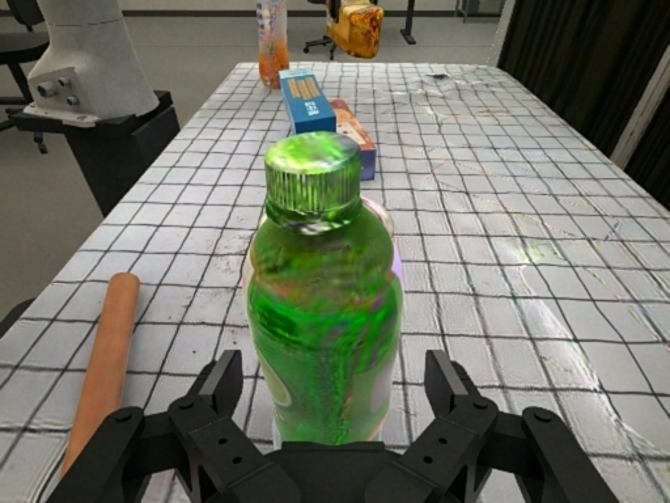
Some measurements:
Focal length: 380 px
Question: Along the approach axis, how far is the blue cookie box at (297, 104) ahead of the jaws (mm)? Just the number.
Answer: 357

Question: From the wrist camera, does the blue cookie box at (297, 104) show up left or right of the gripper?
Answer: left

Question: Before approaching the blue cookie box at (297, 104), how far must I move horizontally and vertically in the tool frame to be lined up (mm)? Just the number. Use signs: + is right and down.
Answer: [-48, -167]

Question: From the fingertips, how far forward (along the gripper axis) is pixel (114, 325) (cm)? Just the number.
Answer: 11.5

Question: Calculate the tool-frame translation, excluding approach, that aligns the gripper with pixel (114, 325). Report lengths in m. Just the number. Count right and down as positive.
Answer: [-0.175, 0.033]

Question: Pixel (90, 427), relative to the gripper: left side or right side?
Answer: left

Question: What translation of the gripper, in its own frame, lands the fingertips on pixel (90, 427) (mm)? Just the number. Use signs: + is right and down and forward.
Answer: [-154, 70, 42]

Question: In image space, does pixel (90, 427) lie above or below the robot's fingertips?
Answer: below

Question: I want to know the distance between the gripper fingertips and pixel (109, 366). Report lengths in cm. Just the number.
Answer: 19.0

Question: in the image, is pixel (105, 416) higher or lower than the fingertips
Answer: lower

